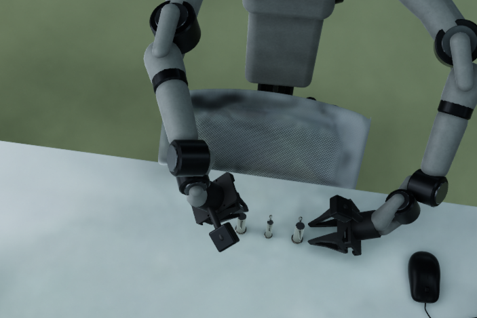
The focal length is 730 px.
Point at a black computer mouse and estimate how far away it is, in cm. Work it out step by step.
Location: (430, 281)
Opposite edges: (424, 251), (424, 303)
Span in the image = 303 - 251 = 52 px
Real span ≈ 10.8 cm
Distance from the camera = focal length · real span / span in the image = 730 · 10.8 / 52 = 151.6 cm
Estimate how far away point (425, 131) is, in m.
2.548
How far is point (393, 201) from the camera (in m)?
1.419
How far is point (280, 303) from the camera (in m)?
1.485
